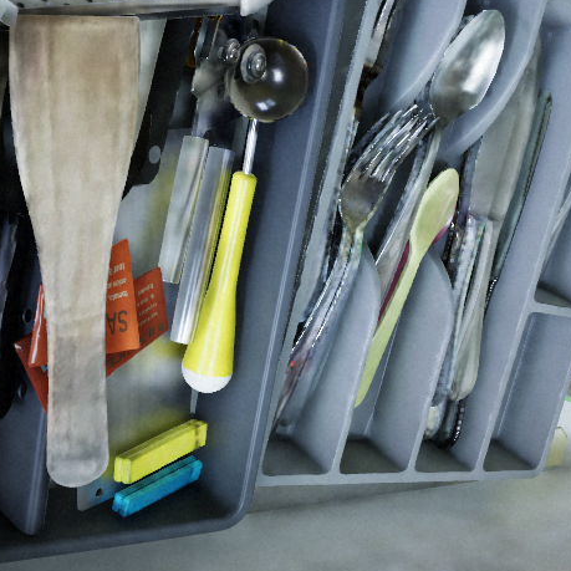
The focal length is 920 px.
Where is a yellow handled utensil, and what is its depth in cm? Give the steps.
Pixel: (279, 86)
Opposite edges: (190, 385), (277, 37)
Apparent size = √((277 − 190)² + (385 − 37)²) = 359 px
Actual size ≈ 17.8 cm
Distance = focal length × actual size / apparent size = 920 × 17.8 / 359 = 45.6 cm
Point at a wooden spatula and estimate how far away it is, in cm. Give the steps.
Pixel: (81, 183)
Opposite edges: (74, 16), (74, 487)
Apparent size = 487 − 16 = 471 px
Actual size ≈ 20.6 cm
Distance = focal length × actual size / apparent size = 920 × 20.6 / 471 = 40.2 cm
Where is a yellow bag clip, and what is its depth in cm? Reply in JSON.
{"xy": [141, 465], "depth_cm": 45.5}
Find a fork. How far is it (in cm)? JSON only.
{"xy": [353, 213], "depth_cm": 50.5}
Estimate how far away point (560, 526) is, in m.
0.62
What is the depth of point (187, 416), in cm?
49.9
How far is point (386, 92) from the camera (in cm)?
51.5
